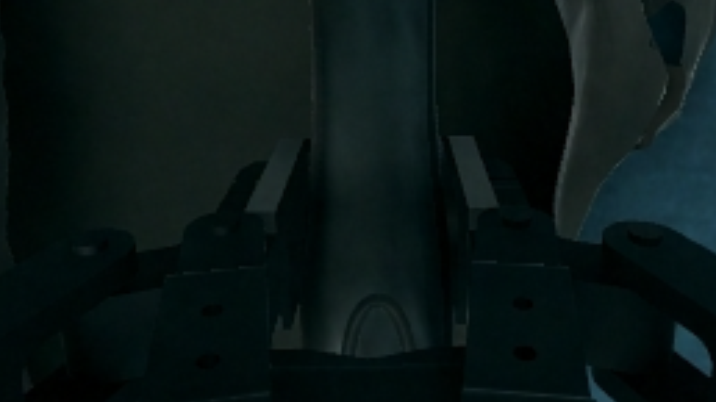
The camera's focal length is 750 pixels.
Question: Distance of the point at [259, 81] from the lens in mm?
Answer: about 234 mm

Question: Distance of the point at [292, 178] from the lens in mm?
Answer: about 135 mm

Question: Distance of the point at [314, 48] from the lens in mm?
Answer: about 135 mm

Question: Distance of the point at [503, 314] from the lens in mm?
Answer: about 85 mm

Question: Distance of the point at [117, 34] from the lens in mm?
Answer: about 234 mm

